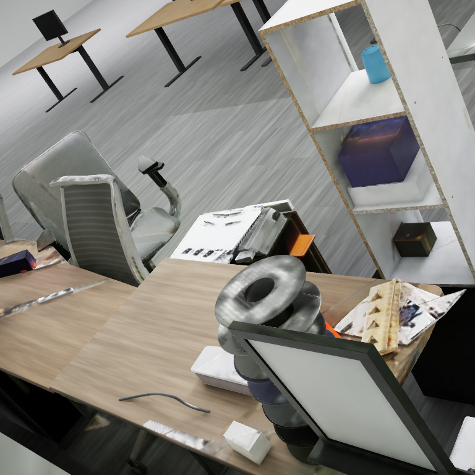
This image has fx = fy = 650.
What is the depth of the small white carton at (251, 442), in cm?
154.0
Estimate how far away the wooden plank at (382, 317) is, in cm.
163.5
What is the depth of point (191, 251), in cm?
285.2
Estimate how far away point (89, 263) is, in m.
2.878
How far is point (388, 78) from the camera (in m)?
1.798
